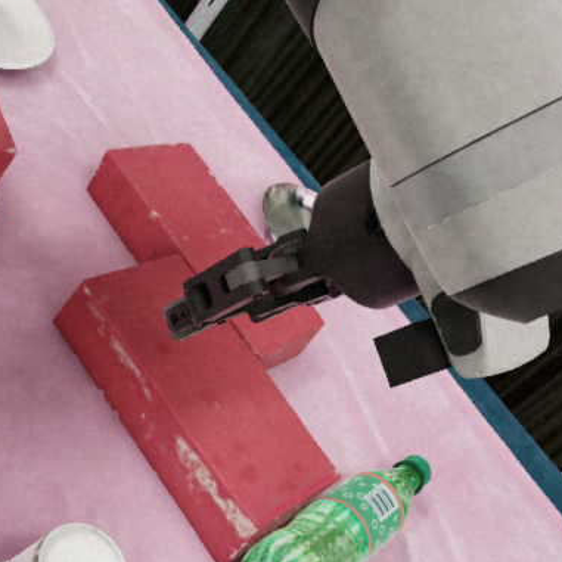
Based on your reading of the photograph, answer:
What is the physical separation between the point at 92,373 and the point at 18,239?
0.14m

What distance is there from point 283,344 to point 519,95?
0.56 metres

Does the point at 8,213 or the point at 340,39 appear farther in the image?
the point at 8,213

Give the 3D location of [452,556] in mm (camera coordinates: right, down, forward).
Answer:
(157, 252, 890)

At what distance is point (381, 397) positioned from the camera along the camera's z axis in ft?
3.21

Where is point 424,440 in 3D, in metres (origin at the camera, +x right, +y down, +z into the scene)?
(0.144, 0.160, 0.976)

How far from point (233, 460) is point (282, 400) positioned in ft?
0.30

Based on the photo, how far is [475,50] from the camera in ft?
1.02

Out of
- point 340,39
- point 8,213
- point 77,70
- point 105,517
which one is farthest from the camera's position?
point 77,70

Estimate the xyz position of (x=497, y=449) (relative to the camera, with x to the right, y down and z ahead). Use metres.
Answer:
(0.233, 0.180, 1.041)

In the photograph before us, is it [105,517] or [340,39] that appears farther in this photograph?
[105,517]

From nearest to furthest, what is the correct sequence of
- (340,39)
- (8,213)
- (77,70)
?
1. (340,39)
2. (8,213)
3. (77,70)

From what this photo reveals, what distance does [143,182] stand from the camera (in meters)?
0.88

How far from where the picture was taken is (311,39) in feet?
1.18

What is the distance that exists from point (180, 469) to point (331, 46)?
461 mm

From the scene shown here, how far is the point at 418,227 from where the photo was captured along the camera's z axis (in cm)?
34.9

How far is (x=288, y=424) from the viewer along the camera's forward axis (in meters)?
0.79

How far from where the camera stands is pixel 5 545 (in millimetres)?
640

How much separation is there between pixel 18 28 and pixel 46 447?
49.3 centimetres

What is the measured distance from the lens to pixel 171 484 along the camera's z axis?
0.74m

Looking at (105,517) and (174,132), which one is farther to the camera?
(174,132)

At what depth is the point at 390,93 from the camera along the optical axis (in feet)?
1.08

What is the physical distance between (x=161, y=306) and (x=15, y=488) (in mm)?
194
